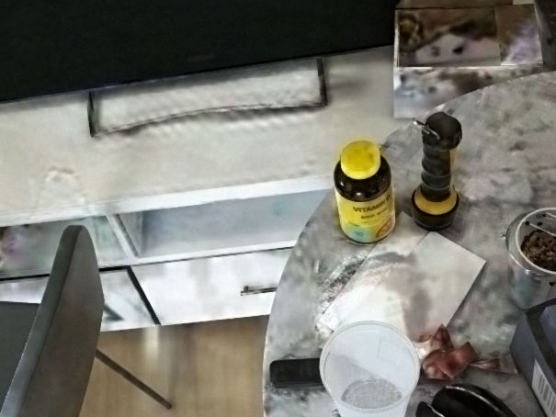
Can you estimate how far the spot at x=254, y=295 is from the clear cup at pixel x=550, y=248?
Answer: 872 mm
Tell me which of the spot at x=154, y=410 and the clear cup at pixel x=550, y=248 sits nearer to the lens.
Answer: The clear cup at pixel x=550, y=248
I need the actual distance from the translucent cup at pixel x=381, y=376 to the spot at x=154, y=410, not the on-screen one.
Answer: 954 mm
